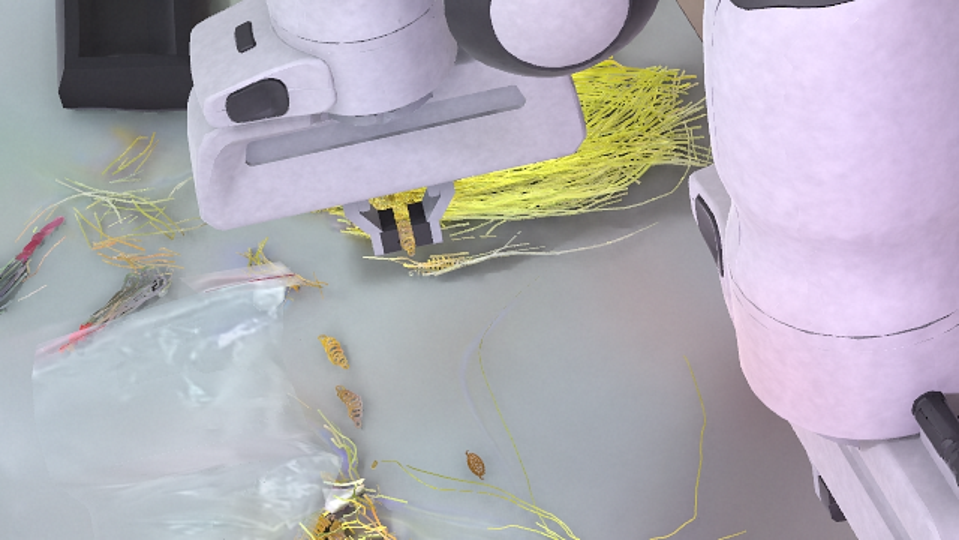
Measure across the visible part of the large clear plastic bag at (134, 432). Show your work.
Physical size ≈ 13.2 cm
Opposite edges: (43, 453), (296, 397)
Size in pixels = sqrt((296 - 43)^2 + (453 - 397)^2) = 259 px
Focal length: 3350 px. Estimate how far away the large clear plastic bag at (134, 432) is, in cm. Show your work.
Depth = focal length * physical size / size in pixels = 3350 * 13.2 / 259 = 170.7 cm
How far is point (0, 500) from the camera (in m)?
1.710
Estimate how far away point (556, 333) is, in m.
1.744
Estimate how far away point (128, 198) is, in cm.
187.6
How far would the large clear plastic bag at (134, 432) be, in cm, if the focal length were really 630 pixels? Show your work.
Depth = focal length * physical size / size in pixels = 630 * 13.2 / 259 = 32.1 cm
